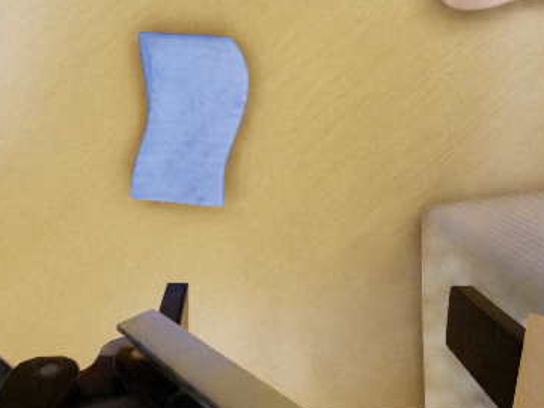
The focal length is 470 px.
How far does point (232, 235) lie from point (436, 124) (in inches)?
6.33

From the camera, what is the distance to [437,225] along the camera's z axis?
31.6 centimetres

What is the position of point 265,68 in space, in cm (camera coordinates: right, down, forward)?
(-0.4, -9.0, 30.5)

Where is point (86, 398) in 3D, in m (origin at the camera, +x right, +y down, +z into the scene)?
(-0.039, 0.040, 0.101)

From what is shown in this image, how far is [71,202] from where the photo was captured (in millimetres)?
319

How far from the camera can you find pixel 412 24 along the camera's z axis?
30.6 centimetres

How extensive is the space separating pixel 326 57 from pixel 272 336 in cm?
20.6

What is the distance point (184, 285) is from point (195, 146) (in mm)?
167

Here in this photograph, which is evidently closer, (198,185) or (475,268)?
(475,268)

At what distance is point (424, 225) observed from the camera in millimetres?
339

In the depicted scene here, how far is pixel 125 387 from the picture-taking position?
0.105m

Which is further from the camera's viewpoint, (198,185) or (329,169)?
(329,169)

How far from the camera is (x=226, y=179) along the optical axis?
32.5 centimetres

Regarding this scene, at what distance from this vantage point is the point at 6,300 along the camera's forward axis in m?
0.335

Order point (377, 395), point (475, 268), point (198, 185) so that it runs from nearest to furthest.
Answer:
point (475, 268), point (198, 185), point (377, 395)

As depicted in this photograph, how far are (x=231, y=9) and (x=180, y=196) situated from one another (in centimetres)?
12.4

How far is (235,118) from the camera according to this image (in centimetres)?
29.9

